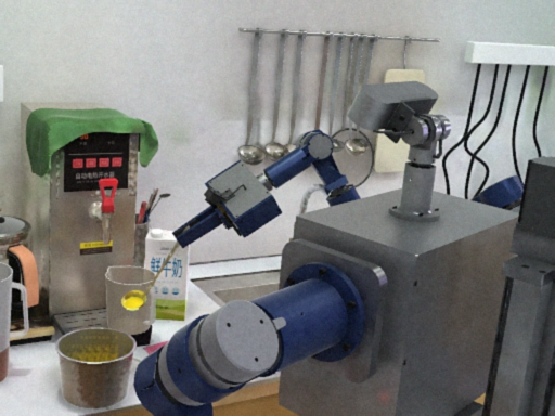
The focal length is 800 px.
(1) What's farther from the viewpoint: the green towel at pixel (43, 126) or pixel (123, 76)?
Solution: pixel (123, 76)
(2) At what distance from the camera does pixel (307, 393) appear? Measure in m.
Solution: about 1.03 m
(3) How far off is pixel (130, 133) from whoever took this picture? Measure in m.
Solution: about 1.63 m
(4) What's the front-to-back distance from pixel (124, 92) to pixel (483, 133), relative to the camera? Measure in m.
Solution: about 0.62 m
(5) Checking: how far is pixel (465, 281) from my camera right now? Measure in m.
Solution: about 1.00 m
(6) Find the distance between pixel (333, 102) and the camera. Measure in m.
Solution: about 2.19 m
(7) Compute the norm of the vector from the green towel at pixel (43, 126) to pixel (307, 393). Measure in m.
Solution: about 0.82 m
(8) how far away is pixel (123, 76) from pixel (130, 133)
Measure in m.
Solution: about 0.30 m
